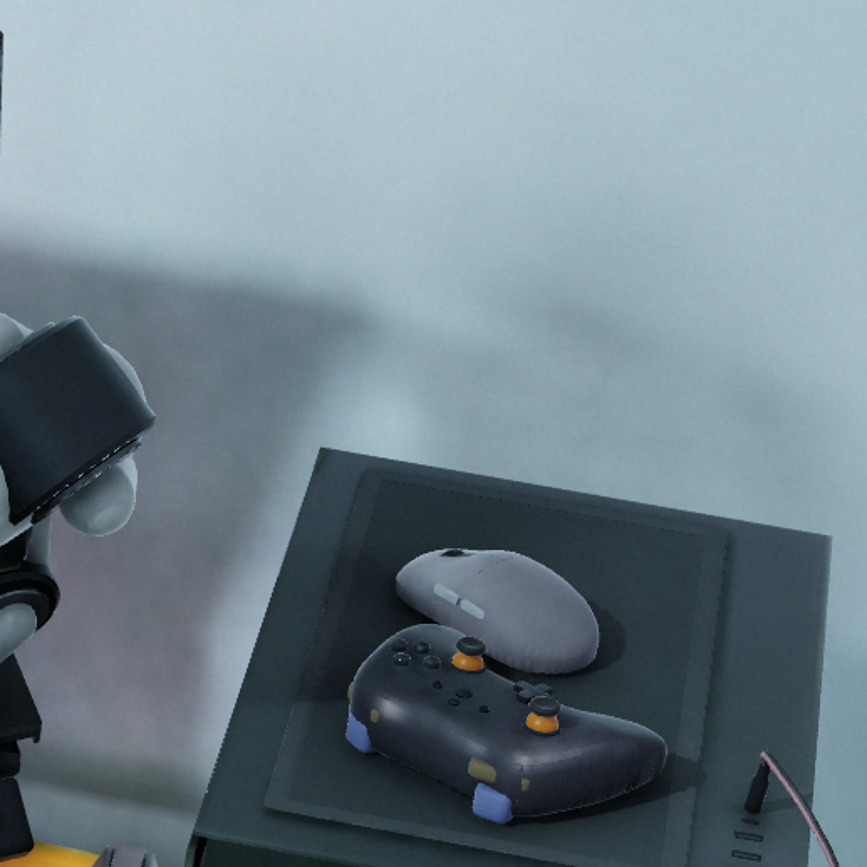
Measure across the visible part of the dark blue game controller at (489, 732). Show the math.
Actual size ≈ 13.6 cm
Opposite edges: (362, 665), (612, 798)
Size in pixels = √((612 − 362)² + (798 − 665)²) = 283 px
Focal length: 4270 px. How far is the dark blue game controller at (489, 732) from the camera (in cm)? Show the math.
Distance = focal length × actual size / size in pixels = 4270 × 13.6 / 283 = 205.2 cm
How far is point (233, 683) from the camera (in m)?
2.699
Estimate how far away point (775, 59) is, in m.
2.427
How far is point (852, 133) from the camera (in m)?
2.435
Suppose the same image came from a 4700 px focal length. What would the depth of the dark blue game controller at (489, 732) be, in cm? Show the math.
Distance = focal length × actual size / size in pixels = 4700 × 13.6 / 283 = 225.9 cm
